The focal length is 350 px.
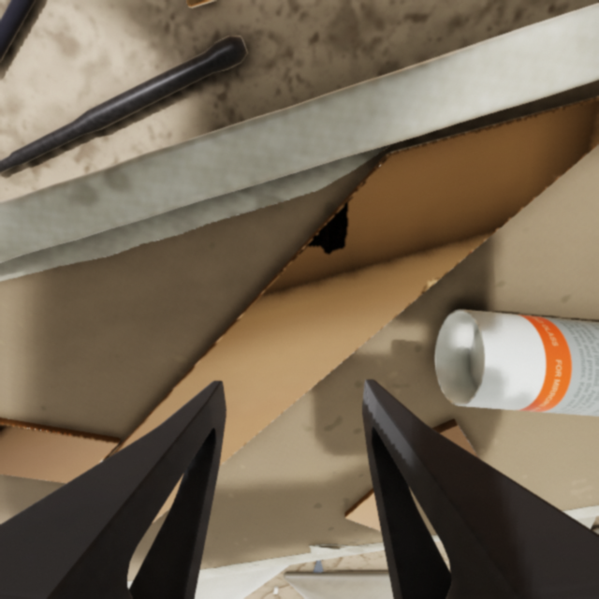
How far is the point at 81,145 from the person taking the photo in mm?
209

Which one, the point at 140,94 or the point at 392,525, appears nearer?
the point at 392,525

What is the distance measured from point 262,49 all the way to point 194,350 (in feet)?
0.55

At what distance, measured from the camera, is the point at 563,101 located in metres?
0.14

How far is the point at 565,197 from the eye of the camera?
0.16 meters

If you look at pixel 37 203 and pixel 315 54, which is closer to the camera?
pixel 37 203

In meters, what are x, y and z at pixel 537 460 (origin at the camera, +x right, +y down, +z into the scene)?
(0.173, 0.118, 0.253)

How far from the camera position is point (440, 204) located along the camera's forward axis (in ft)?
0.50

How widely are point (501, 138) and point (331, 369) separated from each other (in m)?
0.14

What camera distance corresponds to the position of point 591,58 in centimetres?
11.6

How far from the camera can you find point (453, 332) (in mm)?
194

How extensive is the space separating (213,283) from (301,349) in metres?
0.06

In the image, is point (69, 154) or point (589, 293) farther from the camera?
point (69, 154)

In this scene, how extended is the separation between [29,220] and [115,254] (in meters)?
0.04

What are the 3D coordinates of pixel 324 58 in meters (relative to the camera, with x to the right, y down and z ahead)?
(0.013, -0.131, 0.189)

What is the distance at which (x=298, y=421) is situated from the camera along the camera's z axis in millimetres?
229

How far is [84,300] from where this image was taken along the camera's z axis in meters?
0.18
